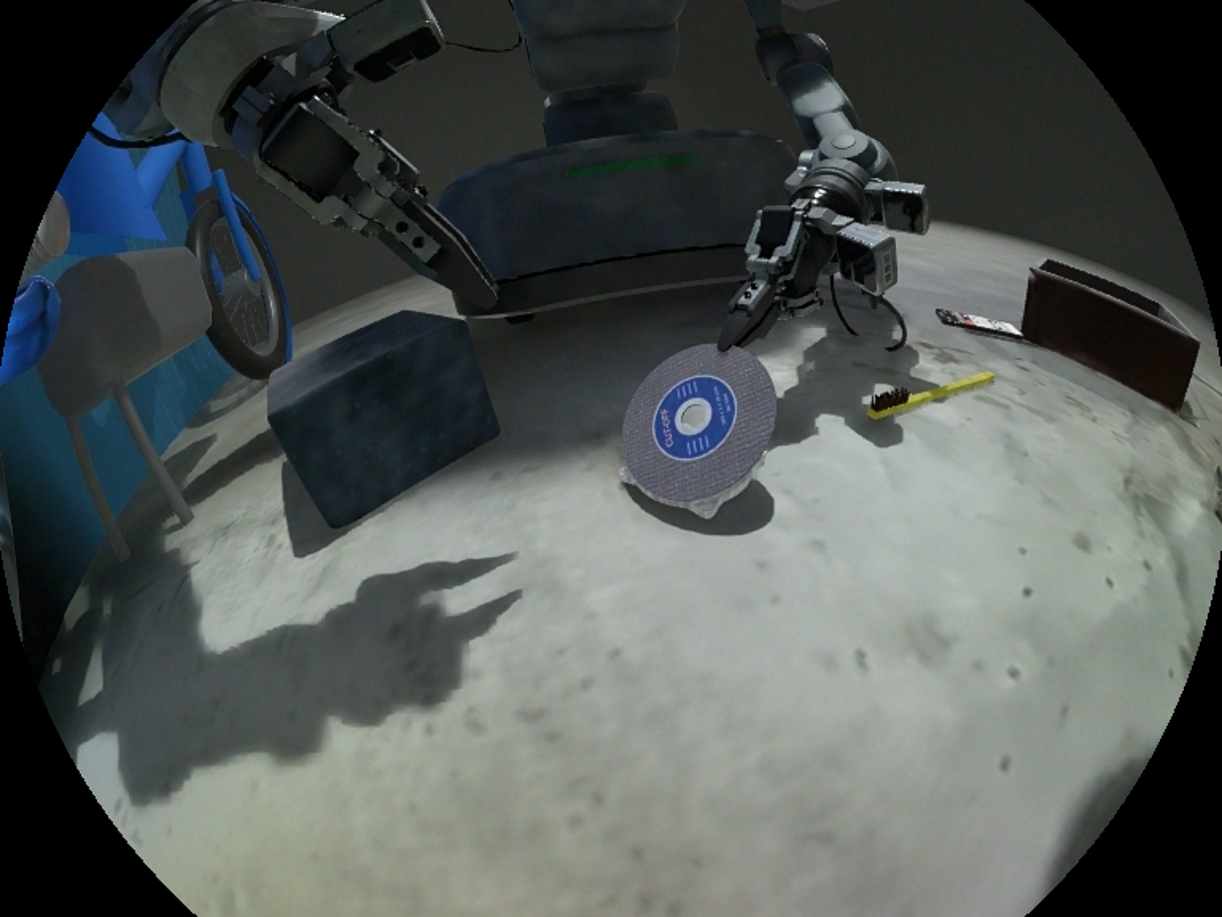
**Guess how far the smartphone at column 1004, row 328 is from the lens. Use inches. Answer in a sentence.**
In this image, the depth of the smartphone at column 1004, row 328 is roughly 16.0 in.

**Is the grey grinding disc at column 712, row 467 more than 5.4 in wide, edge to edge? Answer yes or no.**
No

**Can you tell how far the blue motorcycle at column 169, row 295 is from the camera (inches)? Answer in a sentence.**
Measured from the camera, the blue motorcycle at column 169, row 295 is 14.1 in away.

